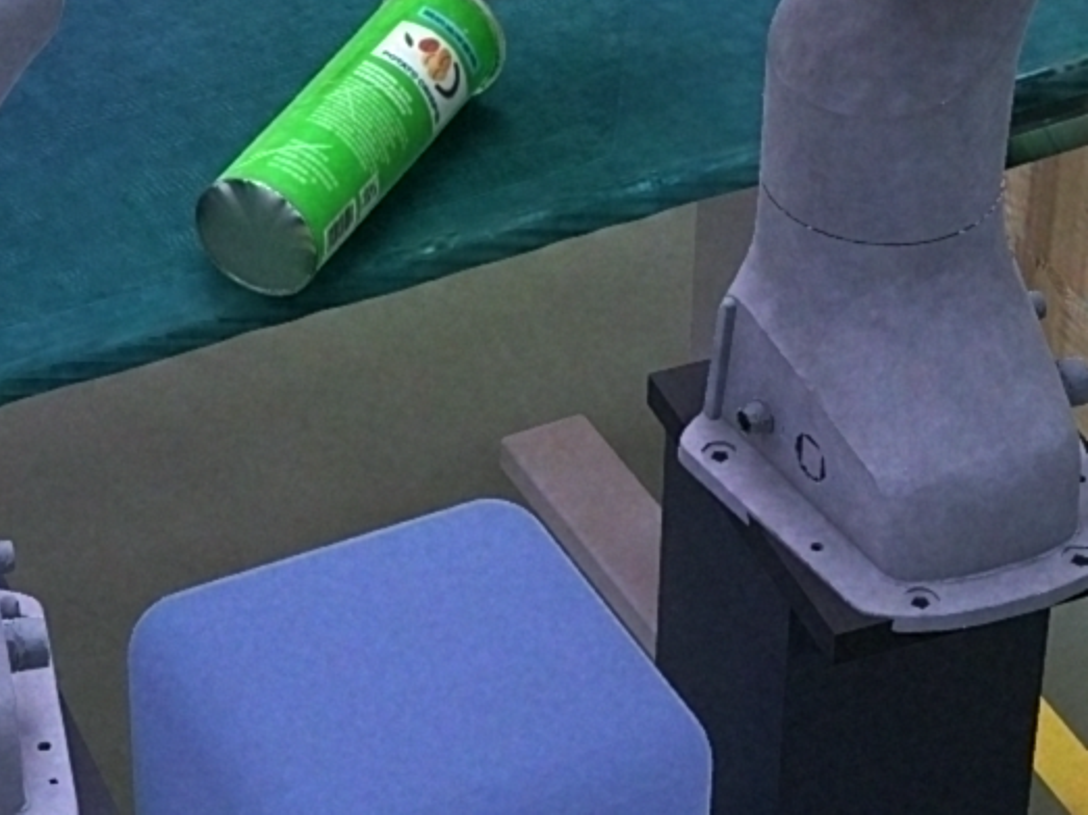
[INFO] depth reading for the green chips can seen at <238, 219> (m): 2.1
